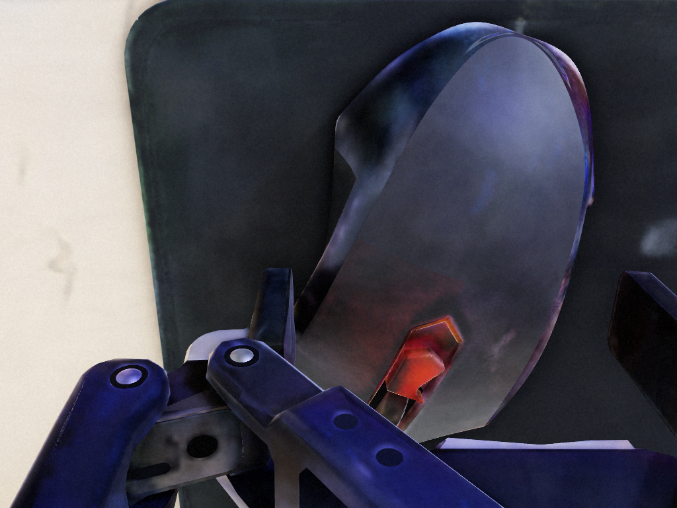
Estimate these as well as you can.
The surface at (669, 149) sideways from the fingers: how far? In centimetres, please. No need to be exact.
right: 6 centimetres

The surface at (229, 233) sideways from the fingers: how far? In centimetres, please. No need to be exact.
left: 6 centimetres

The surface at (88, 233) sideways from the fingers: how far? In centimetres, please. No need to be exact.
left: 10 centimetres

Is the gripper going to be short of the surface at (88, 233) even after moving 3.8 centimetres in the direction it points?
no

